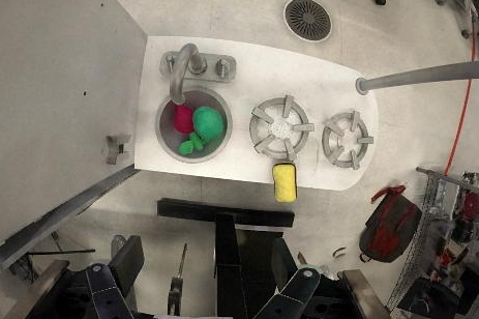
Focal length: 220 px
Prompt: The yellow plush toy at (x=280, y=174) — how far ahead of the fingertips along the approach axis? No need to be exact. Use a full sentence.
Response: Projected onto the approach axis, the distance from the fingertips to the yellow plush toy at (x=280, y=174) comes to 30 cm.

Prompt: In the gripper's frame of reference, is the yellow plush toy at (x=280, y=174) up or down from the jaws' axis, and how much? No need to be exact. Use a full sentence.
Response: In the gripper's frame, the vertical correction needed to align with the yellow plush toy at (x=280, y=174) is 2 cm down.

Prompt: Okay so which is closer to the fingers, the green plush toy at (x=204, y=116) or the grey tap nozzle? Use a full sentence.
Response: Out of the green plush toy at (x=204, y=116) and the grey tap nozzle, the TCP is closer to the grey tap nozzle.

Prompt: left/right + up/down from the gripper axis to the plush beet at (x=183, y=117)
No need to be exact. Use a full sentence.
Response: The sideways and vertical offset from the gripper's axis to the plush beet at (x=183, y=117) is 8 cm left and 9 cm up.

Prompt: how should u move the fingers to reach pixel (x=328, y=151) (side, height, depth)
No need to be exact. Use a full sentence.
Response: Your fingertips get to pixel (x=328, y=151) if you move the hand 25 cm right, 2 cm up and 33 cm forward.

